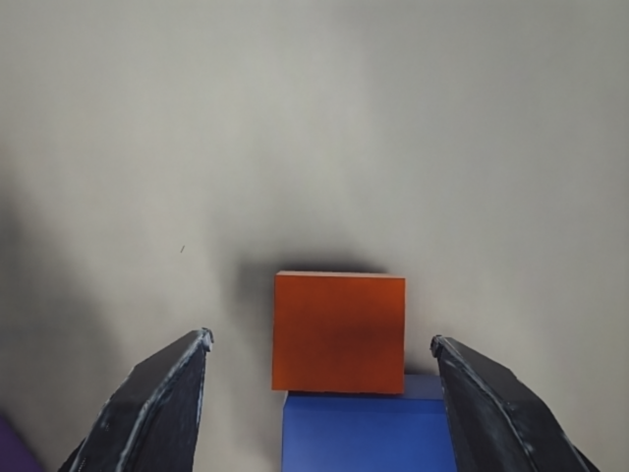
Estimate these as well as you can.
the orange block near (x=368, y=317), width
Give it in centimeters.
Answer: 3.2
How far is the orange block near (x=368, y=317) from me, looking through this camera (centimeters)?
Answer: 9.5
